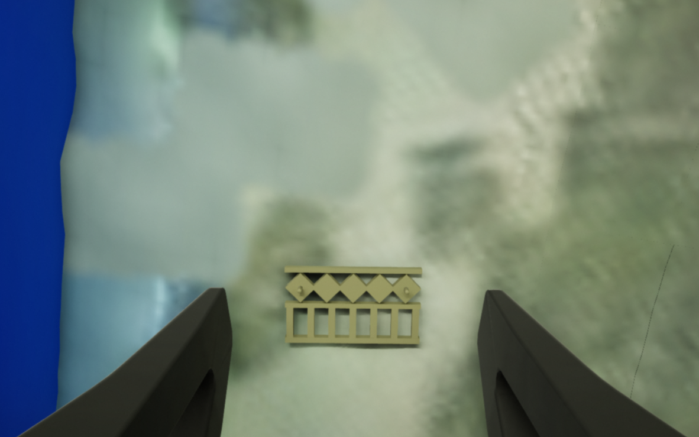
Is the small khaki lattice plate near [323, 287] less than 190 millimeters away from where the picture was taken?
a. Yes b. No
a.
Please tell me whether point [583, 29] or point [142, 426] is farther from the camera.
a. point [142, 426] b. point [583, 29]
b.
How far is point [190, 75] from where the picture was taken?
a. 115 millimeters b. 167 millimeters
a.
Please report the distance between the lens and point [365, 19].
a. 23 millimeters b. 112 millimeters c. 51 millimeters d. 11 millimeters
b.
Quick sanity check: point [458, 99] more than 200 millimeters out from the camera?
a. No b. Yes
a.
